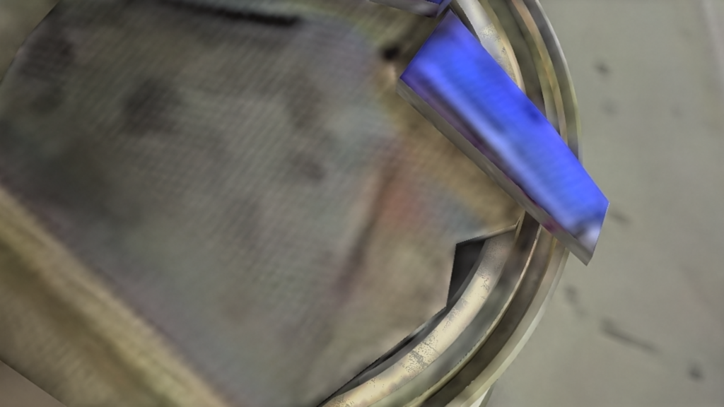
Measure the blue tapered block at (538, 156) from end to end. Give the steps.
Real span: about 5.2 cm
Opposite edges: (420, 48), (605, 217)
Apparent span = sqrt((605 - 420)^2 + (217 - 48)^2) = 251 px
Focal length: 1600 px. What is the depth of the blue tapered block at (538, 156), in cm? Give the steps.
Distance from the camera = focal length * real span / apparent span = 1600 * 5.2 / 251 = 33.1 cm
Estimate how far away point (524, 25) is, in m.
0.356
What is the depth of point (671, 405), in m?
0.410
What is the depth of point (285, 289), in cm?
31.7
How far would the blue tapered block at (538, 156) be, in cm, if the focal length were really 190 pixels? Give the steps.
Distance from the camera = focal length * real span / apparent span = 190 * 5.2 / 251 = 3.9 cm
